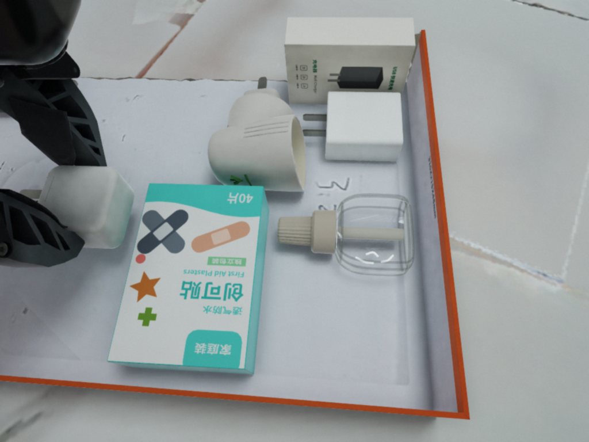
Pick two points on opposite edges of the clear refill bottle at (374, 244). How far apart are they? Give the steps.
Real size ≈ 4.7 cm
Edges: (374, 275), (376, 193)
Size in the image = √((376 - 374)² + (275 - 193)²) = 82 px
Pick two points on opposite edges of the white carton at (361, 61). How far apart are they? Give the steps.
Real size ≈ 7.7 cm
Edges: (286, 61), (411, 61)
Size in the image = 411 - 286 = 125 px
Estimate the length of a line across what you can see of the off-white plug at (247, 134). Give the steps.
Real size ≈ 5.5 cm
Edges: (212, 134), (303, 134)
Size in the image = 303 - 212 = 91 px
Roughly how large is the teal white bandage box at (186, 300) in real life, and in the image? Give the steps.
Real size ≈ 9.9 cm
Edges: (180, 369), (197, 184)
Size in the image = √((197 - 180)² + (369 - 184)²) = 186 px
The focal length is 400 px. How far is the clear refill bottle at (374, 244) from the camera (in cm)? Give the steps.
Depth = focal length × real size / size in the image = 400 × 4.7 / 82 = 22.9 cm
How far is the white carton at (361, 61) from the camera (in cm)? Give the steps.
Depth = focal length × real size / size in the image = 400 × 7.7 / 125 = 24.6 cm
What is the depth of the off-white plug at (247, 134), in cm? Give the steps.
Depth = focal length × real size / size in the image = 400 × 5.5 / 91 = 24.2 cm
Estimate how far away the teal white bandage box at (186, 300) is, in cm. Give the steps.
Depth = focal length × real size / size in the image = 400 × 9.9 / 186 = 21.3 cm
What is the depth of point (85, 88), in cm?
30.7
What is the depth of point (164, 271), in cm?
20.9
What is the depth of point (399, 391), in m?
0.208
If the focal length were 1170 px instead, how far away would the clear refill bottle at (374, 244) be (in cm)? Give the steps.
Depth = focal length × real size / size in the image = 1170 × 4.7 / 82 = 67.1 cm
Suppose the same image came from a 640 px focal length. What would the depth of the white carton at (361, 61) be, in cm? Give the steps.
Depth = focal length × real size / size in the image = 640 × 7.7 / 125 = 39.4 cm
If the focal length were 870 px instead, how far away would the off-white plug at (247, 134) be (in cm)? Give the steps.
Depth = focal length × real size / size in the image = 870 × 5.5 / 91 = 52.6 cm
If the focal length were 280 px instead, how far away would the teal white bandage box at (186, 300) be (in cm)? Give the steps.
Depth = focal length × real size / size in the image = 280 × 9.9 / 186 = 14.9 cm
